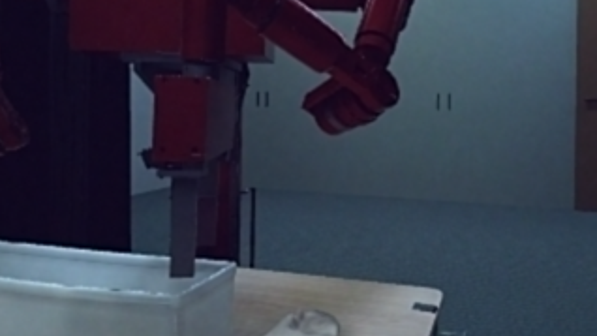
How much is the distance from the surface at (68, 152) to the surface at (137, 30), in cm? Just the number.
121.1
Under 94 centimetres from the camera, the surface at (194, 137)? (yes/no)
yes
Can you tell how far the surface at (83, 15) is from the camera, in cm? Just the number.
81.7
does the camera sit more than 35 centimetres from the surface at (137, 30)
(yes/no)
yes
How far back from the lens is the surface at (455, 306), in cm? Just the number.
221.5
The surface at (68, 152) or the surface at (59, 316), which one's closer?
surface at (59, 316)
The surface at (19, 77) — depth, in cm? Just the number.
214.2
